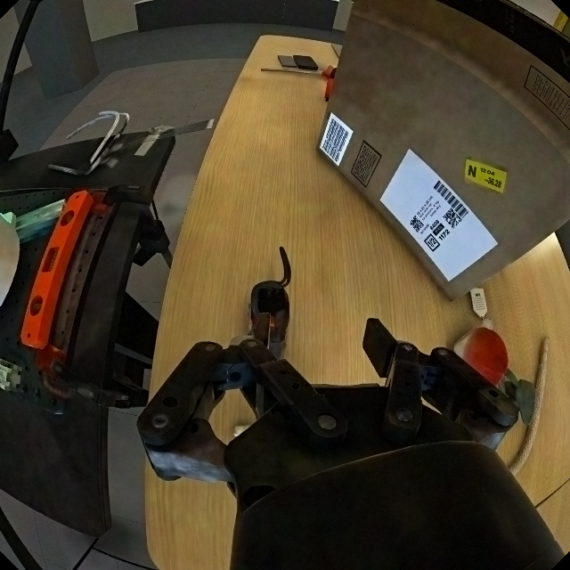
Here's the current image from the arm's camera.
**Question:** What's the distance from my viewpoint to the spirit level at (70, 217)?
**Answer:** The distance from the camera to the spirit level at (70, 217) is 25.4 centimetres.

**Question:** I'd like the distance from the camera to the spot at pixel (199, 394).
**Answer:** The spot at pixel (199, 394) appears at a camera distance of 9.0 centimetres.

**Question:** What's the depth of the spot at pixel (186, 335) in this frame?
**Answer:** The image puts the spot at pixel (186, 335) at a depth of 27.9 centimetres.

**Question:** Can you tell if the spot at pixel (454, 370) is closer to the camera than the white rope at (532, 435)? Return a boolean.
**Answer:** True

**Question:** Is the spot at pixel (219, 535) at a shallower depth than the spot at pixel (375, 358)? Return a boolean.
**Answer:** False

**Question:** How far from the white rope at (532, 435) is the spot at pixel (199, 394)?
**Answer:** A straight line from the spot at pixel (199, 394) to the white rope at (532, 435) would be 48.8 centimetres long.

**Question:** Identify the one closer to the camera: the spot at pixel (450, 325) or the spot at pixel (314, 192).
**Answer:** Between the spot at pixel (450, 325) and the spot at pixel (314, 192), the one more in the foreground is the spot at pixel (450, 325).

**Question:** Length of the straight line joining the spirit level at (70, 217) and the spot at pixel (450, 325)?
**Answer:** From the spirit level at (70, 217) to the spot at pixel (450, 325) it is 52.0 centimetres.

